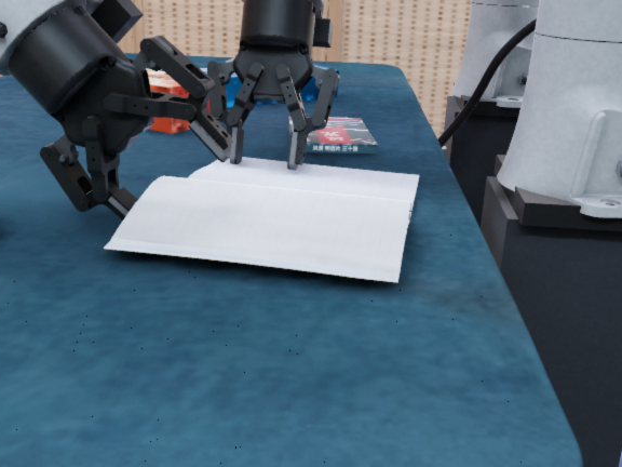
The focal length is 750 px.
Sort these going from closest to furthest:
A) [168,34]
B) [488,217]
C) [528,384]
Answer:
[528,384]
[488,217]
[168,34]

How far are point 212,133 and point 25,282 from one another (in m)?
0.17

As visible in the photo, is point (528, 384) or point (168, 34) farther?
point (168, 34)

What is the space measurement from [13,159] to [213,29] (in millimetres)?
1222

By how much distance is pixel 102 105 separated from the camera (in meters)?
0.57

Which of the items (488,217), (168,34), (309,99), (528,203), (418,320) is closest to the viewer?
(418,320)

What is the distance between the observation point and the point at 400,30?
6.202ft

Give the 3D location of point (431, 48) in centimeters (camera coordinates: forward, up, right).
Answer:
(190.6, 46.9, 30.5)

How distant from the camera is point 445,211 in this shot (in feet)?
2.23

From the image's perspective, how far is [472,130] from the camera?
1149 millimetres

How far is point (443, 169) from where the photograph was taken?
32.20 inches

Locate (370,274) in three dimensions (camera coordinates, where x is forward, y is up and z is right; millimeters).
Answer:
(512, -28, 41)

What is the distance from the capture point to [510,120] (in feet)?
3.74

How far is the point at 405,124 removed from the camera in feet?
3.38

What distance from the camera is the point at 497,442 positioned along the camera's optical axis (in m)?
0.36

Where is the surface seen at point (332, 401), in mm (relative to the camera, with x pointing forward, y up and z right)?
(383, -86, 11)

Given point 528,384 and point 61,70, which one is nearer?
point 528,384

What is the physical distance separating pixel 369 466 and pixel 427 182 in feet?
1.54

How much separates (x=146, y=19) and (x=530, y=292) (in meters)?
1.52

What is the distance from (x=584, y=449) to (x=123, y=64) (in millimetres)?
566

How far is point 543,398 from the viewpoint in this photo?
394mm

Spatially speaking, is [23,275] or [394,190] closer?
[23,275]

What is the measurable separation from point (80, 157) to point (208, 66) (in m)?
0.17
